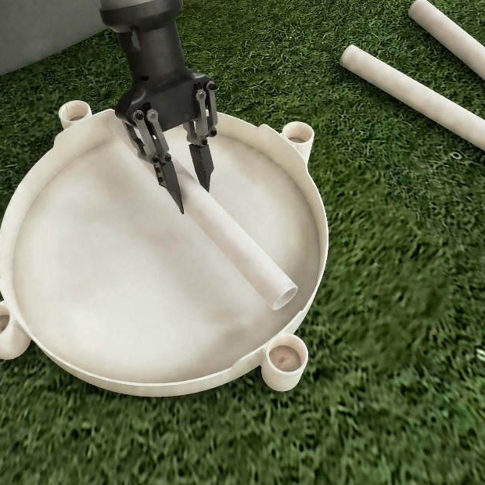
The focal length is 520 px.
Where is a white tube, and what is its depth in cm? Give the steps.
Pixel: (204, 209)
Edges: (211, 241), (234, 221)
Apparent span = √((234 - 211)² + (241 - 221)²) = 30 px
Real span ≈ 2.9 cm
Distance from the camera = focal length · real span / apparent span = 520 · 2.9 / 30 = 50.3 cm
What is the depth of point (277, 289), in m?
0.448
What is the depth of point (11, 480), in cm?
41.1
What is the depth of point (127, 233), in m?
0.542
